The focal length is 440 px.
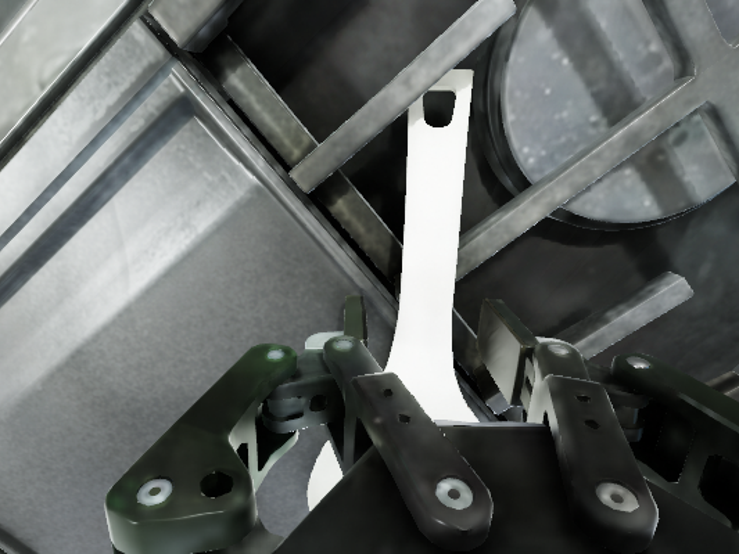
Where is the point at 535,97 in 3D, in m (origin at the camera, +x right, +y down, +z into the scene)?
(0.063, -0.068, 0.172)

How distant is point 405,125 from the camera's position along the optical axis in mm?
195

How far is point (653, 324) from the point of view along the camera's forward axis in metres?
0.23

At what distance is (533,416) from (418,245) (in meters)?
0.07

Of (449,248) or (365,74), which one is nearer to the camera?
(449,248)

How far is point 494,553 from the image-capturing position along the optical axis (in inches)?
2.69

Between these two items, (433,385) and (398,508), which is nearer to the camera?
(398,508)

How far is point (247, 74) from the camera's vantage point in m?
0.16

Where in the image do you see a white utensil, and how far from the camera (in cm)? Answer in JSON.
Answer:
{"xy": [423, 273], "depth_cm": 16.0}

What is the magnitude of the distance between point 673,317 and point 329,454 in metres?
0.18

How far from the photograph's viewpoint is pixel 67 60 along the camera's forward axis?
0.15 meters

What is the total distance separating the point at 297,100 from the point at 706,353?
0.24 meters

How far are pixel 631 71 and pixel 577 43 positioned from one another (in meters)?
0.02

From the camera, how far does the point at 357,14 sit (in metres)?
0.18

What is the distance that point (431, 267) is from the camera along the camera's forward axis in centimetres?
16.0

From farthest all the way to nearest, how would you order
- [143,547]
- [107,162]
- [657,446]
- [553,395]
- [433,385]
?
[433,385] → [107,162] → [657,446] → [553,395] → [143,547]

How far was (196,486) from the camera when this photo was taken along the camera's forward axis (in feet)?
0.24

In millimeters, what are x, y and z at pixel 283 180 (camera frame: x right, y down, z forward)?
(-30, -34, 153)
